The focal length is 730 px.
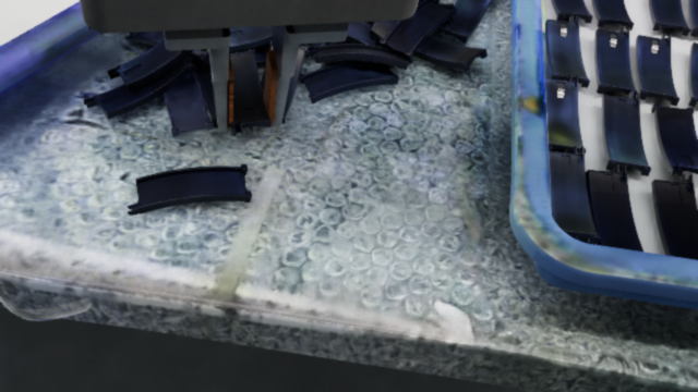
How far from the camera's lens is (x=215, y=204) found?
1.153 ft

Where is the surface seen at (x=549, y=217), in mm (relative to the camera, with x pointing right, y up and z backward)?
(84, -9, -308)

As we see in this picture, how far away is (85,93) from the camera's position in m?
0.40

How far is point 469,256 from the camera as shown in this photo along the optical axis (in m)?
0.34

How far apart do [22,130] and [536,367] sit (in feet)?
0.90

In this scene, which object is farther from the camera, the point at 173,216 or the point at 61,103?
the point at 61,103

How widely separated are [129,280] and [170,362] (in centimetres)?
80.2

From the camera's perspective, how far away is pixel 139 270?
32.4cm

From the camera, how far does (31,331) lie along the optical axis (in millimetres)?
1092

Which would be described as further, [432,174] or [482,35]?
[482,35]

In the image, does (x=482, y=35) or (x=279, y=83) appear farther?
(x=482, y=35)

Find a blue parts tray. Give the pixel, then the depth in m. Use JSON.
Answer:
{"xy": [598, 277], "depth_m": 0.292}

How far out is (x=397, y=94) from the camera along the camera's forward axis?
0.41m

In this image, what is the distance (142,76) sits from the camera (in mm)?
383

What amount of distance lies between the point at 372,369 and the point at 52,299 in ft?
2.66

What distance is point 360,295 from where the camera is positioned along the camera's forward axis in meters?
0.32

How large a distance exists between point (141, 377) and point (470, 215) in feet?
2.71

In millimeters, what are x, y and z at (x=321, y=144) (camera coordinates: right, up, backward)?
(-14, 27, -382)
